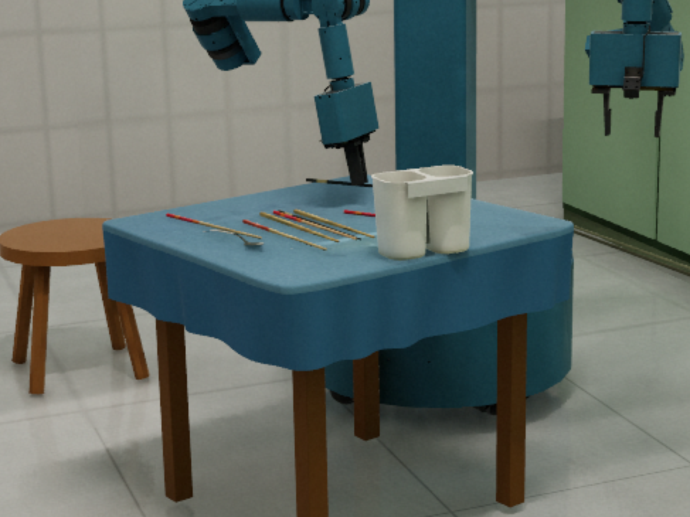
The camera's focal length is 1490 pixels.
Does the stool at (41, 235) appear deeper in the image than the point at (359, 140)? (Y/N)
Y
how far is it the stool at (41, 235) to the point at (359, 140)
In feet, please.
3.1 feet
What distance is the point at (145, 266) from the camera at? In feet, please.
7.9 feet
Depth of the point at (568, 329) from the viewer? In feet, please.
9.8 feet
